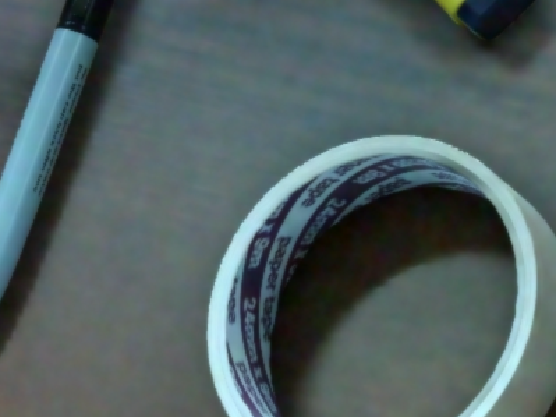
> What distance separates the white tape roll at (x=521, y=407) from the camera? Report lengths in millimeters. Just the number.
659
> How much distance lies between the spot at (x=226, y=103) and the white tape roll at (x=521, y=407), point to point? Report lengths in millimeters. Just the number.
136
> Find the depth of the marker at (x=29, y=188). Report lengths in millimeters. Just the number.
755
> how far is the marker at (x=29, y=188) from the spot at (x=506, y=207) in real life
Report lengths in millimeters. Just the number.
152
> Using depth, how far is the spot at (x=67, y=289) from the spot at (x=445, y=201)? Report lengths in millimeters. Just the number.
113
